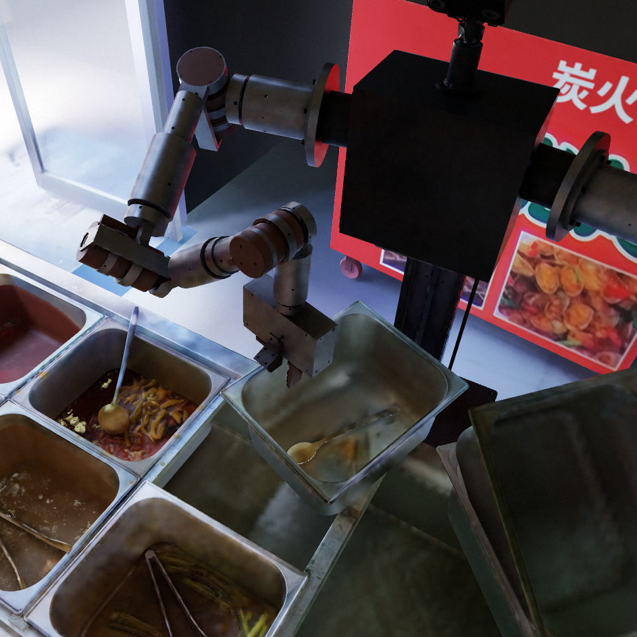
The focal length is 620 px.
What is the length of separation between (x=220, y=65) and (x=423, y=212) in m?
0.424

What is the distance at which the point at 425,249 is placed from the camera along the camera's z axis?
3.551 feet

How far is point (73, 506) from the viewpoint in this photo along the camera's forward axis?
1179mm

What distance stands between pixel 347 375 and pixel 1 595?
681 millimetres

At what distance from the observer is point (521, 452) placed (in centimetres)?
97.1

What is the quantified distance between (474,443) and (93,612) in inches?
27.06

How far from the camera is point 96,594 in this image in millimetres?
1023

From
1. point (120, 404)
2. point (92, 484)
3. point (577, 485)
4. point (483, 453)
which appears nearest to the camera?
point (483, 453)

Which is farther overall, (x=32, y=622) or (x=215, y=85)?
(x=215, y=85)

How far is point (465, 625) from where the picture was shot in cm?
107.7

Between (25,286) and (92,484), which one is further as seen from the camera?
(25,286)

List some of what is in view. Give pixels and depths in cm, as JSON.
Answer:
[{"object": "serving spoon", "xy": [299, 450], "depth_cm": 111.8}, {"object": "steel food tray", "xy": [69, 403], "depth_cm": 130.4}, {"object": "empty metal trays", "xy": [481, 556], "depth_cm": 90.9}, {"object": "long ladle", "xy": [115, 413], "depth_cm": 123.0}]

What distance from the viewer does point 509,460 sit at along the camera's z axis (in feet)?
3.161

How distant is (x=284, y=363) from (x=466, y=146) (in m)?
0.466

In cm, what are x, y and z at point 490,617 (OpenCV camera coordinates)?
(30.0, 52.0, 108.9)

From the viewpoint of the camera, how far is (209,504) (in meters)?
1.210

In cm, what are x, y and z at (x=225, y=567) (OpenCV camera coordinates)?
(-15.8, 42.6, 106.8)

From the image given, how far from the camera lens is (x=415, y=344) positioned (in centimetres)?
110.4
